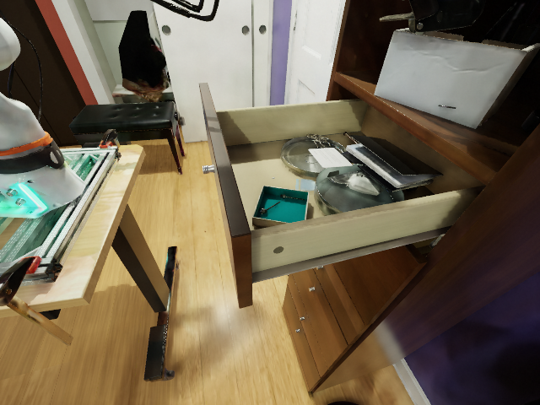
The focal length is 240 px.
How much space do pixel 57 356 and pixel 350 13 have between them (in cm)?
158.1

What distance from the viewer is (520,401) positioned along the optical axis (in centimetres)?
60.4

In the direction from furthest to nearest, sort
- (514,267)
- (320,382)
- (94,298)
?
(94,298) → (320,382) → (514,267)

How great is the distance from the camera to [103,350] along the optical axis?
3.486 feet

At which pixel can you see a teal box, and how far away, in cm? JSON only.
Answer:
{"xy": [297, 208], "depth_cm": 35.5}

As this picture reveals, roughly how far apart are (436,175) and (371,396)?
1.053 metres

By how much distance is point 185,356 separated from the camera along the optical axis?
105.7 cm

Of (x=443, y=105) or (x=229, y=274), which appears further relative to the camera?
(x=229, y=274)

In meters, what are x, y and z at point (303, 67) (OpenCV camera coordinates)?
(0.208, -0.839, 1.493)

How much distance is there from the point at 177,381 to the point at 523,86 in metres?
1.390

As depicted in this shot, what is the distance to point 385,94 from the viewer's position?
14.17 inches

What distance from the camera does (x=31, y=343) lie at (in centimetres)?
107.1

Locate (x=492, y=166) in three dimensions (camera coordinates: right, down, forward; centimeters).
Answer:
(22.0, -3.5, 23.7)

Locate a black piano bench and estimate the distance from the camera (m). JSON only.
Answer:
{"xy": [107, 116], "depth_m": 1.671}

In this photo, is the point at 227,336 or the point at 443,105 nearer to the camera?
the point at 443,105

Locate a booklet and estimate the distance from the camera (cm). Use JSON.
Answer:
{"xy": [407, 170], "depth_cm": 33.9}

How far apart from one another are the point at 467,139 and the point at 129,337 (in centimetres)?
139.1

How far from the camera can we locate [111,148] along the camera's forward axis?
0.841 metres

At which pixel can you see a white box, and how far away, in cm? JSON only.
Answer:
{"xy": [445, 57], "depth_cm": 28.8}

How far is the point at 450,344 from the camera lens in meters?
0.777

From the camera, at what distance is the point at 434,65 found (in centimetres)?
29.9
